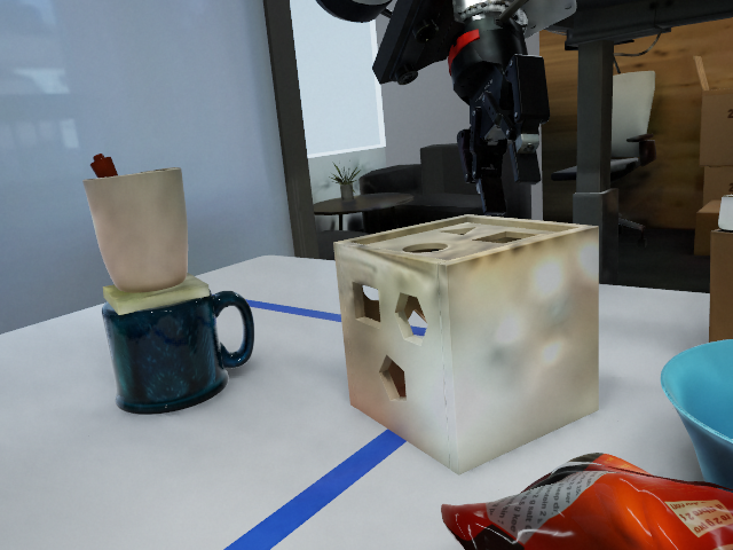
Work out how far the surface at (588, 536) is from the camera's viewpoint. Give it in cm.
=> The camera sees the surface at (588, 536) at a depth of 24.5 cm.
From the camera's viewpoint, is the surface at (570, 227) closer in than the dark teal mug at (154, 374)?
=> Yes
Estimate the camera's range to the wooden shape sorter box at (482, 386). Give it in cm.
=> Looking through the camera, the wooden shape sorter box at (482, 386) is about 40.4 cm away.
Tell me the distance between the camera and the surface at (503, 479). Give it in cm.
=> The depth at the surface at (503, 479) is 39.7 cm.
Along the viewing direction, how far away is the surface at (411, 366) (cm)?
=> The surface at (411, 366) sits 42.8 cm from the camera.
